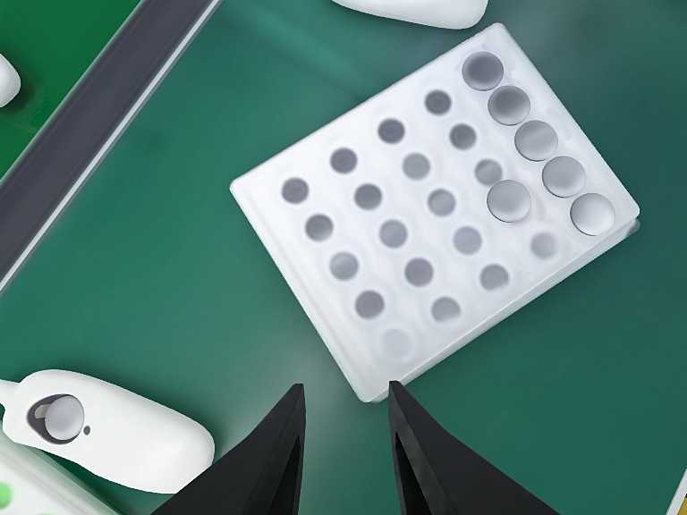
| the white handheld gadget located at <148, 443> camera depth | 15 cm |
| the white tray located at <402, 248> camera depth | 16 cm |
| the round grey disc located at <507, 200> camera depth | 16 cm |
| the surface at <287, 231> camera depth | 16 cm |
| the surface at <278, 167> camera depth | 16 cm |
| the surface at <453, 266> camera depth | 16 cm |
